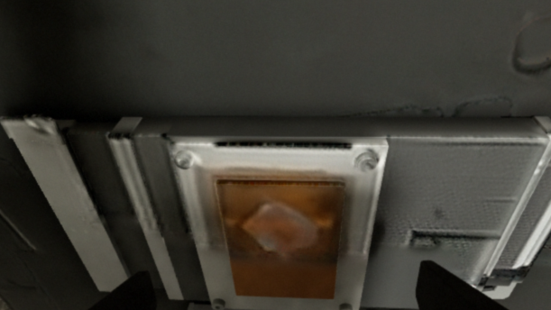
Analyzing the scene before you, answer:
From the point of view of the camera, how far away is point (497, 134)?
0.337 ft

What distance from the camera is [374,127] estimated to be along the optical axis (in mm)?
108

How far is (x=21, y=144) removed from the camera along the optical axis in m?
0.12

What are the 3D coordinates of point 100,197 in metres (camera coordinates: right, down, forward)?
(-0.063, 0.016, 0.132)

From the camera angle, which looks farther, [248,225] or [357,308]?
[357,308]

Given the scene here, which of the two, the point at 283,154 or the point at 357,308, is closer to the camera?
the point at 283,154

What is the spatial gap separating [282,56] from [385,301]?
111 mm

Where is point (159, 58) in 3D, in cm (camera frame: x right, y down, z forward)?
(-3.4, -2.8, 10.7)

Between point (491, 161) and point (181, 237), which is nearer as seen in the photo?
point (491, 161)

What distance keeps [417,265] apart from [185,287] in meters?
0.10

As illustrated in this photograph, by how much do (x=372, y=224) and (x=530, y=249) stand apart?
67 mm

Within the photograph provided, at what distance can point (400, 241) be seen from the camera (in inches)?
5.09

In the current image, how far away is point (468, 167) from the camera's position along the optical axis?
4.25 inches

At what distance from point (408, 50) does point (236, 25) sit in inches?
1.88

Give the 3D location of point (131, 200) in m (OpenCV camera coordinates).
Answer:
(-0.052, 0.016, 0.132)

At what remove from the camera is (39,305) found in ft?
0.65

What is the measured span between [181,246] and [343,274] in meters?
0.06

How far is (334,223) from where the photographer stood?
11.8 cm

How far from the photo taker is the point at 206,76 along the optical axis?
0.11 metres

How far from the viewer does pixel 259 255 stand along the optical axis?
131mm
